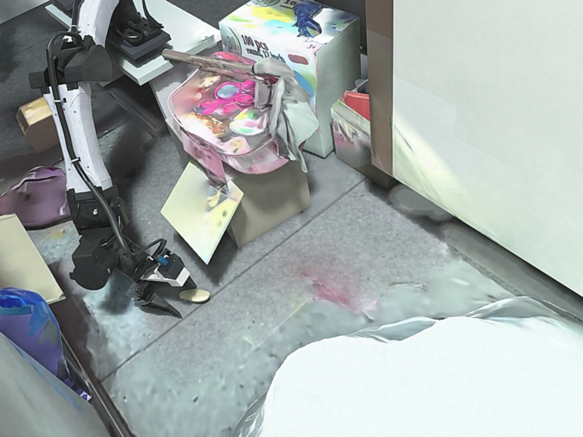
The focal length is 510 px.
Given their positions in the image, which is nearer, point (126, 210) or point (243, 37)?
point (126, 210)

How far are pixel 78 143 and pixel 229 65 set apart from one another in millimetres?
333

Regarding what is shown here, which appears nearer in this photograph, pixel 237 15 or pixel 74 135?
pixel 74 135

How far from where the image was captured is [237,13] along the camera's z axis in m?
1.107

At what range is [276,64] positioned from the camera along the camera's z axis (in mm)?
946

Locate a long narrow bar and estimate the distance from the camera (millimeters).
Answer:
(233, 66), 997 millimeters

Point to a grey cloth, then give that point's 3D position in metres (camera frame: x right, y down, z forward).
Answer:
(298, 118), at (0.012, -0.175, 0.889)

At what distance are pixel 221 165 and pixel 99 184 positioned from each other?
8.08 inches

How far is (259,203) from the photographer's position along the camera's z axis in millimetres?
1024

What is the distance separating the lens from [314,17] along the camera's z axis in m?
1.084

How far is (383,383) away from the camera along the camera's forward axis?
65.2 cm

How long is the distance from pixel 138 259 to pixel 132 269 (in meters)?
0.019

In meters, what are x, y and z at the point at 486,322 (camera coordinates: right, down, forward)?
(0.282, 0.151, 0.734)

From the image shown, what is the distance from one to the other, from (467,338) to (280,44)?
0.665 metres

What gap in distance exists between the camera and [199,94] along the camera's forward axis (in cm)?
101.4

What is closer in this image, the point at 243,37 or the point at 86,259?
the point at 86,259

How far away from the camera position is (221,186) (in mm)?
938

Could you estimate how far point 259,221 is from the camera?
106.0 centimetres

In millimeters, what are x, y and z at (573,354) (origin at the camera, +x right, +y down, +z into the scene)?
(398, 193, 719)
